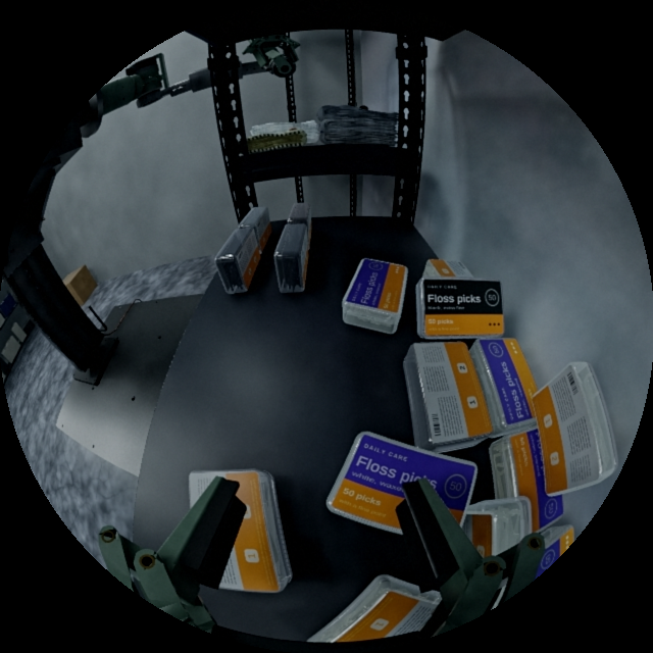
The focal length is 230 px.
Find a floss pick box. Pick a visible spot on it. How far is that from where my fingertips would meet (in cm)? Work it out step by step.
Where the fingertips would meet: at (320, 484), depth ~ 9.4 cm
Floss pick box: at (373, 285), depth ~ 22.5 cm
Forward = object depth - fingertip depth = 22.5 - 9.4 = 13.1 cm
Right of the fingertips ~ 5.1 cm
Down from the fingertips ~ -12.1 cm
Distance = sqrt(forward**2 + right**2 + down**2) = sqrt(13.1**2 + 5.1**2 + (-12.1)**2) = 18.5 cm
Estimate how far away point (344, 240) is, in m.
0.355
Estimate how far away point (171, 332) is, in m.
0.513
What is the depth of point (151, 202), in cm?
113.3
